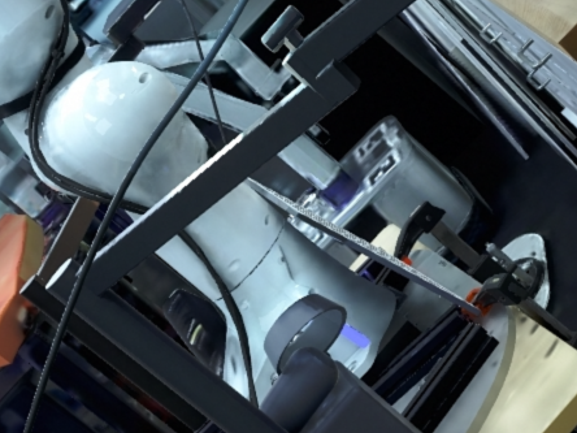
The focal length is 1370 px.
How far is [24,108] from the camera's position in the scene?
1.311 m

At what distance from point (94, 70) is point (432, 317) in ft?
1.403

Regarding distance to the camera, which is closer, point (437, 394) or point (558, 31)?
point (437, 394)

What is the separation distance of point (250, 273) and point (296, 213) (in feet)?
0.406

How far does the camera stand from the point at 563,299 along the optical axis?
3018 millimetres

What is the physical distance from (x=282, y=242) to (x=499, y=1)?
19.84 inches

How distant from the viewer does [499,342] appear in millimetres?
1231

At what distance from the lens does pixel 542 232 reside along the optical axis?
3345 mm

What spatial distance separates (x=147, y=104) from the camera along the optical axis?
3.987ft

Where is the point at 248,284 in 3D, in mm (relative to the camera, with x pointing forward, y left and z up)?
(1325, 38, -65)

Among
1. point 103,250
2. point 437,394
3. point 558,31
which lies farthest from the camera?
point 558,31

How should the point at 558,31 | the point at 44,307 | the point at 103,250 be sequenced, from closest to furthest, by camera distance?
the point at 103,250 < the point at 558,31 < the point at 44,307

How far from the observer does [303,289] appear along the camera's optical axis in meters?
1.328

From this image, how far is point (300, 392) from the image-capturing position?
107.8 cm

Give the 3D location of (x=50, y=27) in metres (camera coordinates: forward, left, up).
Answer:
(1.280, 0.223, 0.176)

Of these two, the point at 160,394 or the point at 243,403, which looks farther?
the point at 160,394

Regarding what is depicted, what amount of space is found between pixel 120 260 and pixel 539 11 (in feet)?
2.322

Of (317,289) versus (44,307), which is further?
(44,307)

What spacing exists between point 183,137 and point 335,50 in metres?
0.424

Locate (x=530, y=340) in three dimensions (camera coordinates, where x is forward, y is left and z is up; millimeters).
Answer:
(1210, -214, -109)

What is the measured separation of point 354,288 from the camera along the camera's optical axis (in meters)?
1.361

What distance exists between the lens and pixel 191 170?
50.53 inches

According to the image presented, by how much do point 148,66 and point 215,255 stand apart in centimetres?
19.6
